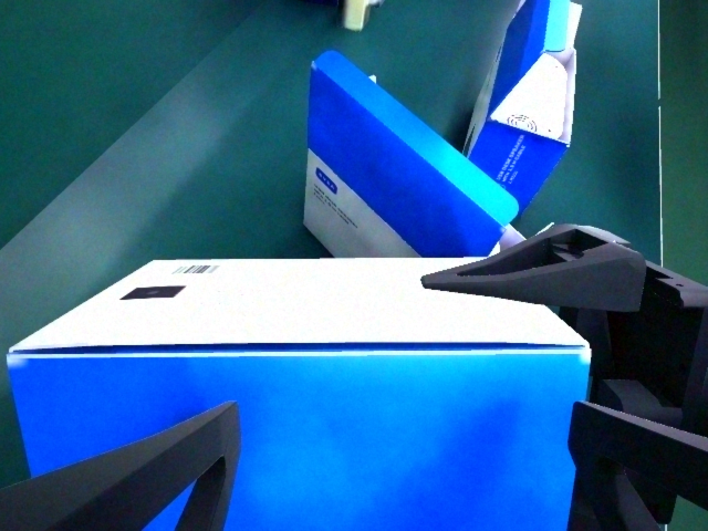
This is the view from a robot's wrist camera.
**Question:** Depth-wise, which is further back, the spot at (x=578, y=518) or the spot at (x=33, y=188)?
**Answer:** the spot at (x=33, y=188)

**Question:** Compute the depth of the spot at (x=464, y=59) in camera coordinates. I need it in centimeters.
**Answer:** 68 cm

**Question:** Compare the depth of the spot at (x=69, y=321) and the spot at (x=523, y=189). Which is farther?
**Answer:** the spot at (x=523, y=189)

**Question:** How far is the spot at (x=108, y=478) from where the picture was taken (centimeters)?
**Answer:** 6 cm

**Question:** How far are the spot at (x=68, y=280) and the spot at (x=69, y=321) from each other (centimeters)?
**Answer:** 29 cm

